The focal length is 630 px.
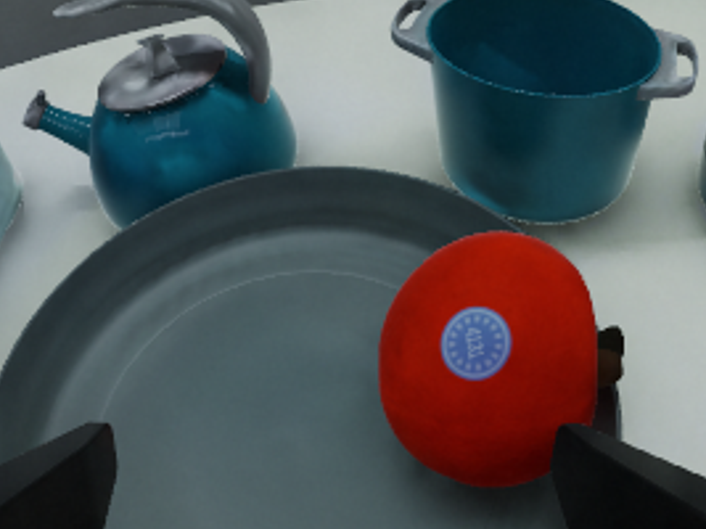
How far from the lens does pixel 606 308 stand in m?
0.271

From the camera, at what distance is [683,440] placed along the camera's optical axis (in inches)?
8.84

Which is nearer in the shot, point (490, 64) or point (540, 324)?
point (540, 324)

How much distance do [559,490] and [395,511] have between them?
4.91 inches

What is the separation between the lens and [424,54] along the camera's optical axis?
0.924 feet

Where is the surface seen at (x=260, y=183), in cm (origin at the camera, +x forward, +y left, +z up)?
(30.1, 4.4, 3.9)

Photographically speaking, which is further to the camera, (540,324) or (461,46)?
(461,46)

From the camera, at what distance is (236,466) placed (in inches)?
9.35

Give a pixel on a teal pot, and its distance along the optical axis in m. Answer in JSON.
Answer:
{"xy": [580, 80], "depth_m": 0.342}

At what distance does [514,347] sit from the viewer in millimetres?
172

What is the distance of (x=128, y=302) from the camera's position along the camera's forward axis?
0.297m

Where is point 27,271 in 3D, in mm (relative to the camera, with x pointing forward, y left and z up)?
(338, 190, -1)

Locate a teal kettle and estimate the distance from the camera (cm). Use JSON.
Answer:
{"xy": [128, 173], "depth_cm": 30.2}

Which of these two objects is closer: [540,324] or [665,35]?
[540,324]

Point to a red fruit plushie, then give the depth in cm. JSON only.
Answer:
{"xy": [490, 313], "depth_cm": 17.7}

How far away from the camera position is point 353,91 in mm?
405

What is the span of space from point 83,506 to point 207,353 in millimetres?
190

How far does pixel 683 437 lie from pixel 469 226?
128mm

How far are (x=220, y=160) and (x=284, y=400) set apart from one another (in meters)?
0.124

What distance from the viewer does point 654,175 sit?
0.323 metres
